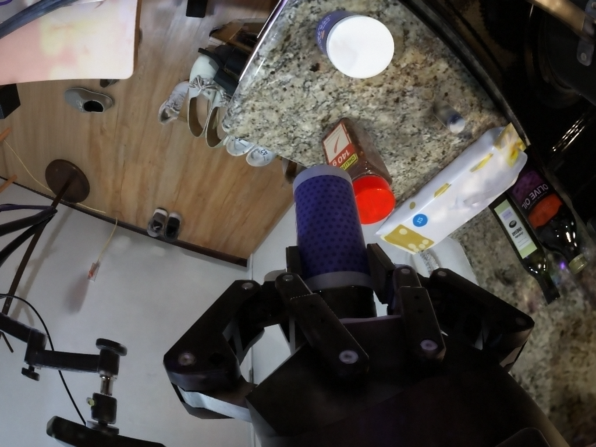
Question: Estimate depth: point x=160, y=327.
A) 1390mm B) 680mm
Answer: A

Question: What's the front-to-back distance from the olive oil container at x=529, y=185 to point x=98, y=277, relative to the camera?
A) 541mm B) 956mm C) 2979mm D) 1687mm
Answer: B

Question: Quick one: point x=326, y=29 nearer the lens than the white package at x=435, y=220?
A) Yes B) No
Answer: A

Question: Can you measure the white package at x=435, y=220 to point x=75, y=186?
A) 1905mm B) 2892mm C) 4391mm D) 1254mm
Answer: A

